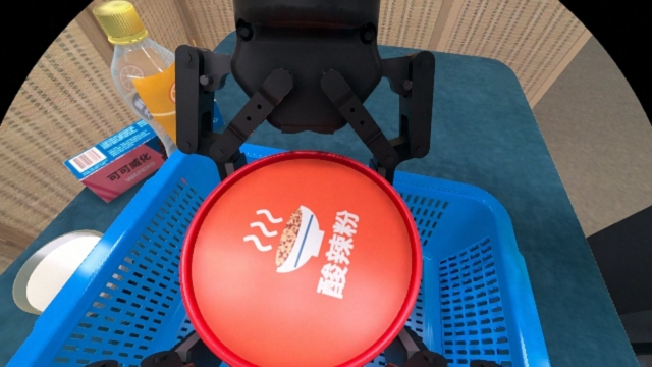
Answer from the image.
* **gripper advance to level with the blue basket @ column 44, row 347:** 1.3 inches
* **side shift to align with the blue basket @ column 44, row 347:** left by 7.1 inches
